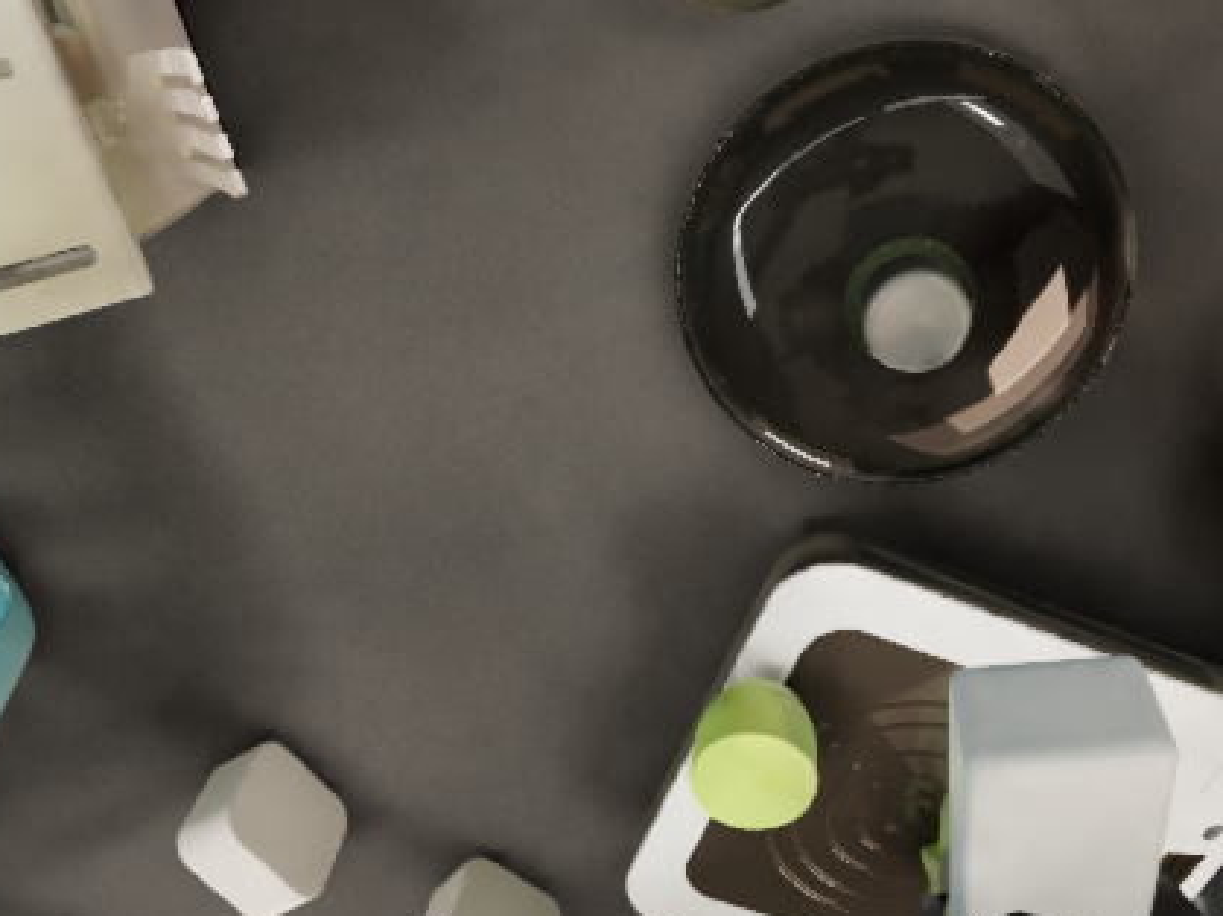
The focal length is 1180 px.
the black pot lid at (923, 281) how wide 11.2 centimeters
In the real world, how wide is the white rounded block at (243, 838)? 4.9 centimeters
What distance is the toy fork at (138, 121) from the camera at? 21.4 centimeters
